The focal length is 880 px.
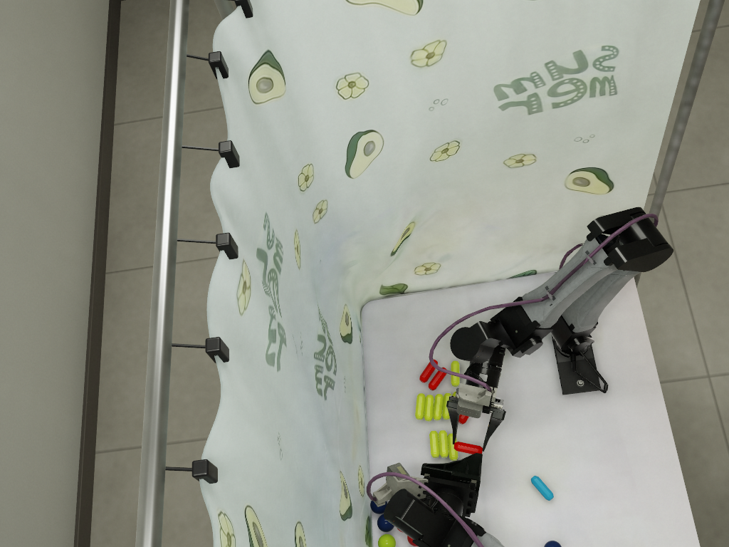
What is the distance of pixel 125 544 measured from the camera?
2.484 m

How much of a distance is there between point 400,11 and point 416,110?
0.197m

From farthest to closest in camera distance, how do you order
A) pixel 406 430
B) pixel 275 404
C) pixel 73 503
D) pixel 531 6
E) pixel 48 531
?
1. pixel 73 503
2. pixel 48 531
3. pixel 406 430
4. pixel 531 6
5. pixel 275 404

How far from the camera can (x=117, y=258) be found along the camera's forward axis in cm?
290.5

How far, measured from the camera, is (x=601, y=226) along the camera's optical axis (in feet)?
4.677

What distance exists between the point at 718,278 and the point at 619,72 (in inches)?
58.51

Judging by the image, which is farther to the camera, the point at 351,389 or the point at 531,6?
the point at 351,389

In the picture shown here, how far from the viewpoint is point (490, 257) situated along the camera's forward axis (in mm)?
1786

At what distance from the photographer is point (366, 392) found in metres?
1.794

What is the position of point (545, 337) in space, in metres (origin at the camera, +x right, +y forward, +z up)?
(0.369, 1.789, -0.131)

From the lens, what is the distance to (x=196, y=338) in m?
2.734

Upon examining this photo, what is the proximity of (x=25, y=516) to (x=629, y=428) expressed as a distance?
1.477 meters

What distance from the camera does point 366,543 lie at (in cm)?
162.5

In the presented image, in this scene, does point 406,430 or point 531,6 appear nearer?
point 531,6

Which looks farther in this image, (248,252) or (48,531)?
(48,531)

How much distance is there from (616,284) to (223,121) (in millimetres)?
1907

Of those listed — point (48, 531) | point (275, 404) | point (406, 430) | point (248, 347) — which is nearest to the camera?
point (248, 347)

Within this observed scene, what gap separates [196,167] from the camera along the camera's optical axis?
118.90 inches

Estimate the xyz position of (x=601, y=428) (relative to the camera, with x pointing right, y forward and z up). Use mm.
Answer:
(456, 1693, -298)

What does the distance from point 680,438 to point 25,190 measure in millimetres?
1921

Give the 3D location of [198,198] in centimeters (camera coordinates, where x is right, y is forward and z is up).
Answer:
(-55.8, 296.3, 25.3)

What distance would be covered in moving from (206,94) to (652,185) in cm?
156.8

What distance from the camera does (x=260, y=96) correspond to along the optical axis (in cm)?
107.3
